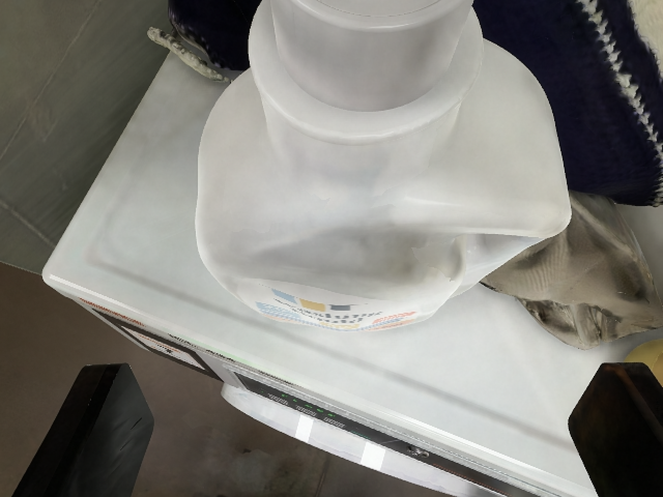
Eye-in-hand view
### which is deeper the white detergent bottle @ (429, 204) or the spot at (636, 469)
Of the white detergent bottle @ (429, 204) and the spot at (636, 469), the camera is farther from the white detergent bottle @ (429, 204).

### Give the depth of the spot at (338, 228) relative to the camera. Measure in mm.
The z-distance from the camera to the spot at (338, 228) is 139 mm.

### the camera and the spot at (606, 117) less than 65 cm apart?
Yes

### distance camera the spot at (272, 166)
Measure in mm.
The depth of the spot at (272, 166) is 144 mm.

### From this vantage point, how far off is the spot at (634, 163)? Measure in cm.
The z-distance from the camera to the spot at (634, 163) is 29.9 cm.

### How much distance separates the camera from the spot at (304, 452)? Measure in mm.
The distance between the lens and the spot at (304, 452) is 1372 mm.

